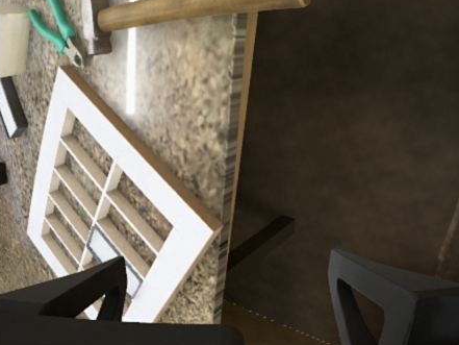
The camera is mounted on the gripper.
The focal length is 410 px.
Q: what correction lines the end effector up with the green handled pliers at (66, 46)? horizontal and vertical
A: 204 millimeters to the left / 84 millimeters up.
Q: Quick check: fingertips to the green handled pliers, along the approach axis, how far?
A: Approximately 362 millimeters.
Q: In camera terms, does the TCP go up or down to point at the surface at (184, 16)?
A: Up.
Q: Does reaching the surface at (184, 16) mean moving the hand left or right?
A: Left.
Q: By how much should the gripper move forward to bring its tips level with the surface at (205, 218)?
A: Approximately 225 millimeters.
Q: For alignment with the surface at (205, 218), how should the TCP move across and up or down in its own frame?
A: 21 millimeters to the left / 88 millimeters down.
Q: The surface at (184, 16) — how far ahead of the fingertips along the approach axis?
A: Approximately 231 millimeters.
